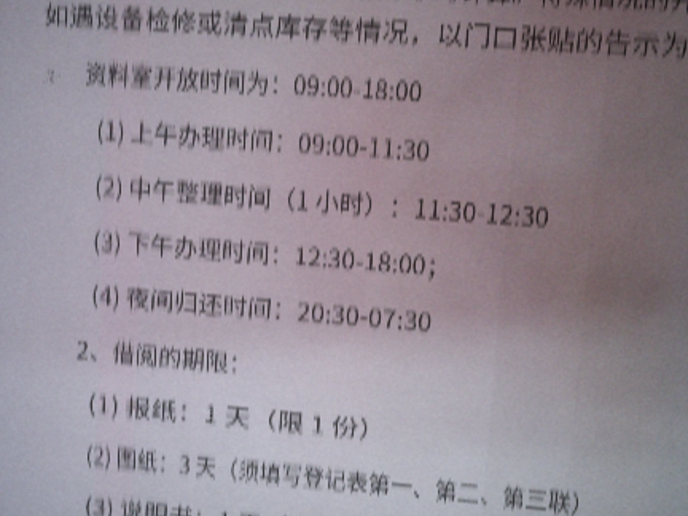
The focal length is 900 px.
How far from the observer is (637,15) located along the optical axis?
0.145 meters

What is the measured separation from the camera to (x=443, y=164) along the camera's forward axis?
0.152 metres

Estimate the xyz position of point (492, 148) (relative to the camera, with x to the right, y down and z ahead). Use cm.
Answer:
(2.5, -1.8, 15.0)

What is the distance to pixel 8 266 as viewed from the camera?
162 mm

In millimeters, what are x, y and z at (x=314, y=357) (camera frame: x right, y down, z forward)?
(-5, 17, 158)

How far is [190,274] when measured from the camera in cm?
15.9

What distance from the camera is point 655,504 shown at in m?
0.153

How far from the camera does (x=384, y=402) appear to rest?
6.18 inches

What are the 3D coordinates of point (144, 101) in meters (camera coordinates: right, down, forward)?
(-0.035, -0.027, 0.156)

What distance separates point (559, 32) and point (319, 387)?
7.2 cm

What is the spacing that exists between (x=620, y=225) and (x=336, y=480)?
2.59 inches

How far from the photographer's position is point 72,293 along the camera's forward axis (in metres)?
0.161

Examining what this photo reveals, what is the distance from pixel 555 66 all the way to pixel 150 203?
0.238ft

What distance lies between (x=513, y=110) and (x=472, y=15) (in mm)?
17

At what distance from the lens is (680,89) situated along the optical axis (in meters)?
0.146

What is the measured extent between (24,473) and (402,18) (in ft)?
0.348

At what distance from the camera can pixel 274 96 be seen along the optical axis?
154 millimetres
